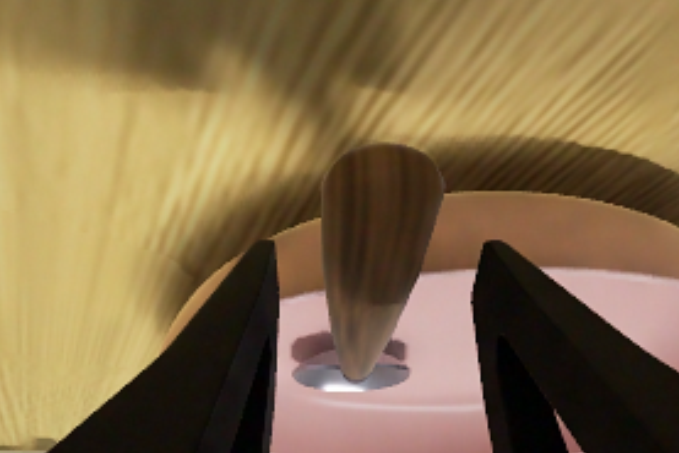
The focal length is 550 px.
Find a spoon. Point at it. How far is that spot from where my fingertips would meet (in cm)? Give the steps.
Where the fingertips would meet: at (377, 267), depth: about 9.2 cm
Spoon: at (383, 228), depth: about 6.6 cm
Ahead = object depth - fingertip depth = 6.6 - 9.2 = -2.6 cm
Right of the fingertips: about -0.1 cm
Down from the fingertips: about -0.7 cm
Total distance = sqrt(ahead^2 + right^2 + down^2) = sqrt((-2.6)^2 + (-0.1)^2 + (-0.7)^2) = 2.7 cm
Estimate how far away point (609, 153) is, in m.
0.131
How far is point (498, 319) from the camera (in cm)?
7.9
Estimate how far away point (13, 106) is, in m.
0.119
